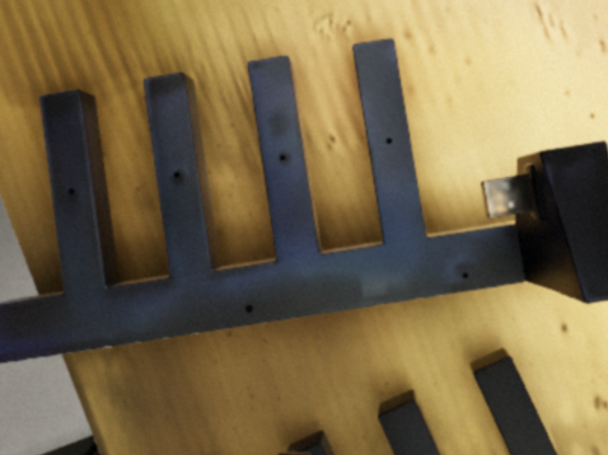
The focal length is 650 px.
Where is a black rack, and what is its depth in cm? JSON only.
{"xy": [563, 201], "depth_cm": 19.1}
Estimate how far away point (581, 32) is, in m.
0.260
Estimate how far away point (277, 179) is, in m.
0.245
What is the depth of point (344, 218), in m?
0.263
